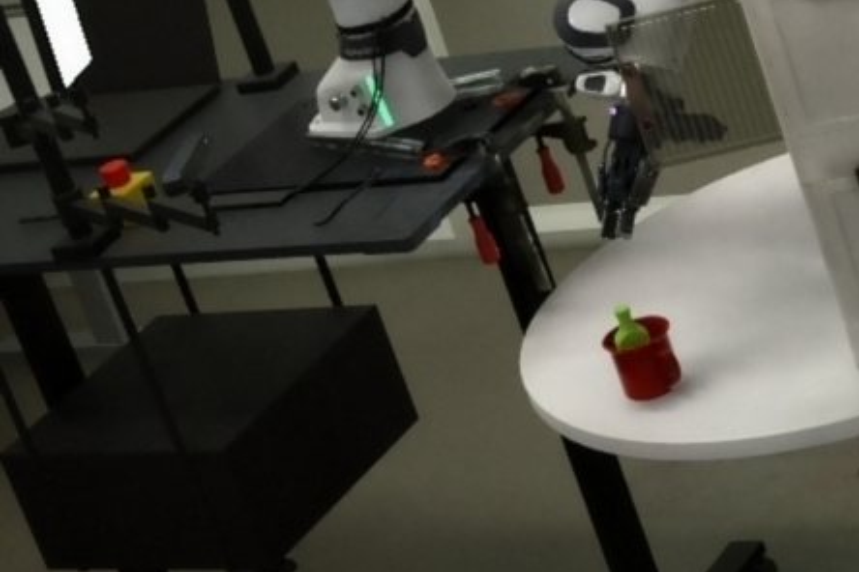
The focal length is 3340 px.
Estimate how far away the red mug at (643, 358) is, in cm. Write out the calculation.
Actual span ≈ 8.1 cm
Edges: (615, 370), (672, 347)
Span in pixels = sqrt((672 - 615)^2 + (370 - 347)^2) = 61 px
Distance from the camera = focal length * actual span / span in pixels = 3340 * 8.1 / 61 = 443.5 cm
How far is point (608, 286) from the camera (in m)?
4.710
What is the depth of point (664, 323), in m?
4.342
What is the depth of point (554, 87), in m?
4.771
